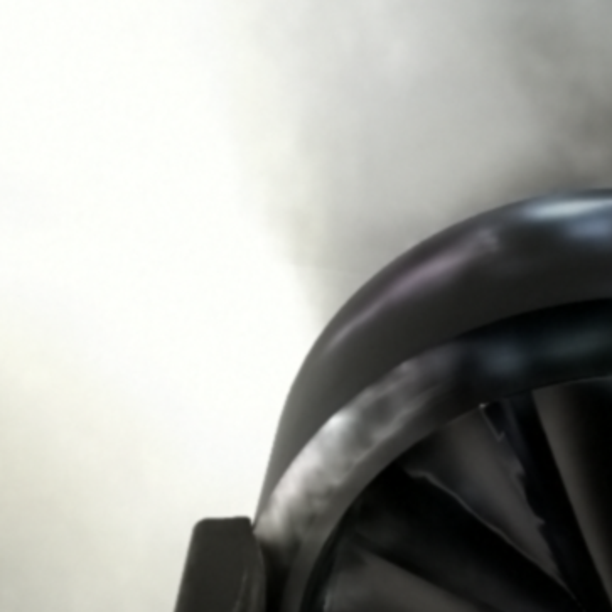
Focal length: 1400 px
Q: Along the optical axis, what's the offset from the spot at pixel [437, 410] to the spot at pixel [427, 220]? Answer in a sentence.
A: The gap is 5.8cm.
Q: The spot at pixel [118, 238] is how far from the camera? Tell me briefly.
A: Roughly 19.8cm.
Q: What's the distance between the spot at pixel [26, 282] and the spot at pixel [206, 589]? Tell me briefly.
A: About 8.1cm.
